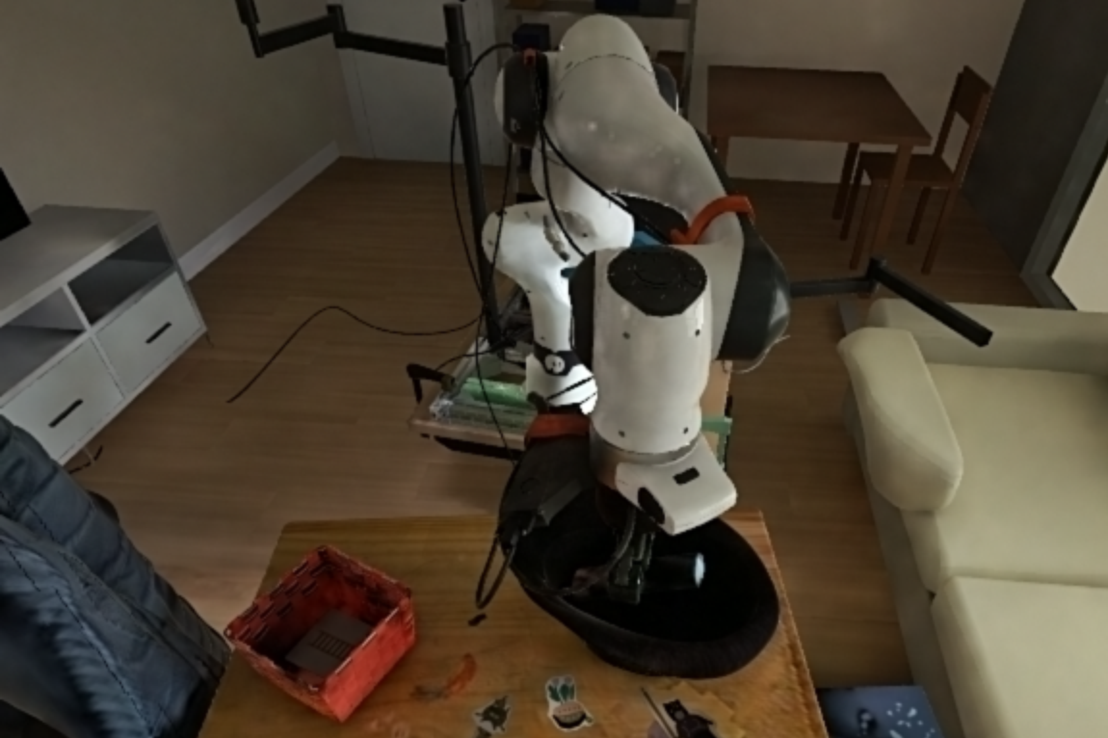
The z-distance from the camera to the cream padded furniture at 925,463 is 1.67 m.
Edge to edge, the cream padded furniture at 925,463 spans 0.21 m.
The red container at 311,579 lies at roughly 0.74 m from the camera.
